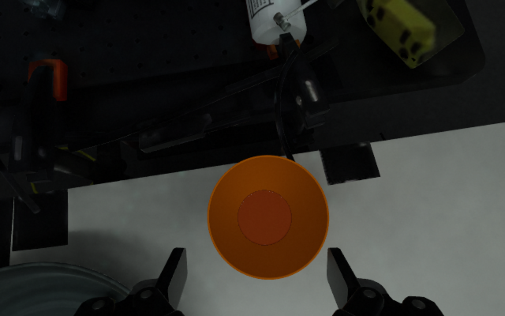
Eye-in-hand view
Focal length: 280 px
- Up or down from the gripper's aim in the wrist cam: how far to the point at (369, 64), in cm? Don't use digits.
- Up twelve centimetres
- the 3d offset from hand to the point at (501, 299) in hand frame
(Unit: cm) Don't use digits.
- Right twenty-one centimetres, down seven centimetres, forward four centimetres
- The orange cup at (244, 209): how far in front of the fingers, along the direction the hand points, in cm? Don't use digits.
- Seven centimetres
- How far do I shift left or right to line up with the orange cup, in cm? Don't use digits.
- Left one centimetre
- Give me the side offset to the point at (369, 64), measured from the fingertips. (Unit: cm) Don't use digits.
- Right eleven centimetres
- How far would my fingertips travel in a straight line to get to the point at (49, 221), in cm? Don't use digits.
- Twenty centimetres
